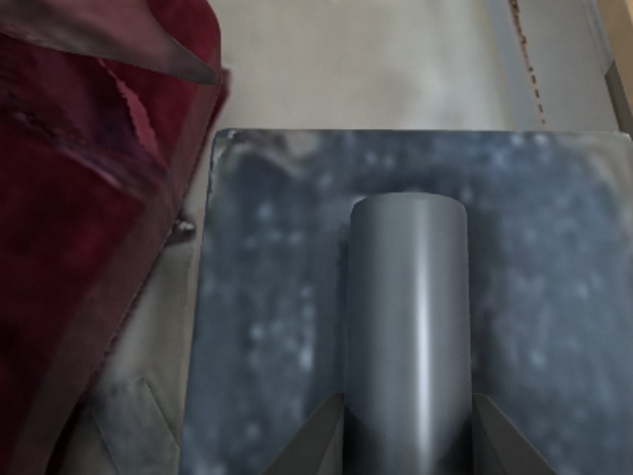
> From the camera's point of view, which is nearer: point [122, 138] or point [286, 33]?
Pretty sure it's point [122, 138].
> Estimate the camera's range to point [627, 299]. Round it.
Point [627, 299] sits about 0.12 metres away.
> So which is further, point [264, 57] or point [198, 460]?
I'd go with point [264, 57].
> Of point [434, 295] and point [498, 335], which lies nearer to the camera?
Point [434, 295] is in front.
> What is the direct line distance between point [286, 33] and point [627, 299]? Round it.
Roughly 0.23 metres.
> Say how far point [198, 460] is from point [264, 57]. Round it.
Approximately 0.22 metres.
